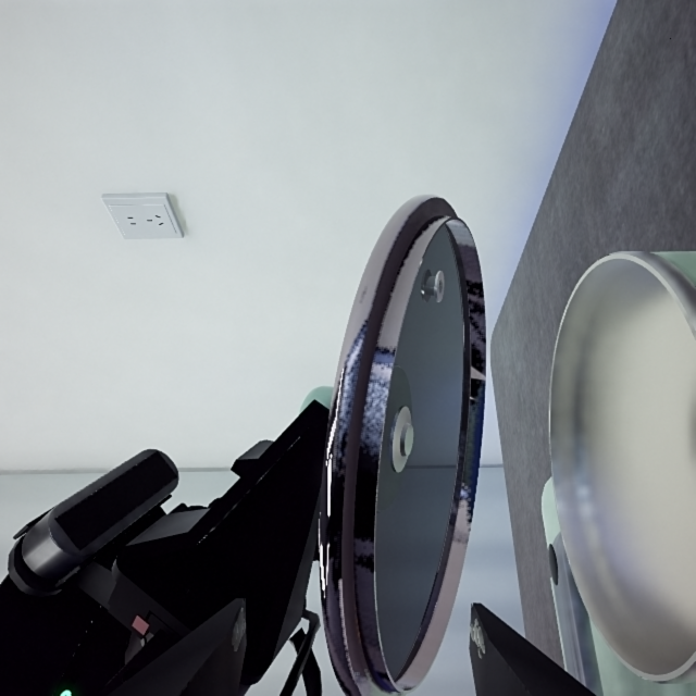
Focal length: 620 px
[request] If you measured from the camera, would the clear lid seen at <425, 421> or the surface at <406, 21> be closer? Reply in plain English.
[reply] The clear lid seen at <425, 421>, I think.
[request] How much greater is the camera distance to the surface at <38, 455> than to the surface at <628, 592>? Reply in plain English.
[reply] The surface at <38, 455> is farther by 1.441 m.
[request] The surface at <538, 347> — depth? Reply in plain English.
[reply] 0.822 m from the camera.
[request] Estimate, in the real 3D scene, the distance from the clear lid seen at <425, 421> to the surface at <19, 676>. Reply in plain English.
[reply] My estimate is 0.192 m.
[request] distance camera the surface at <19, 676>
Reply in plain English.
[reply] Roughly 0.247 m from the viewpoint.
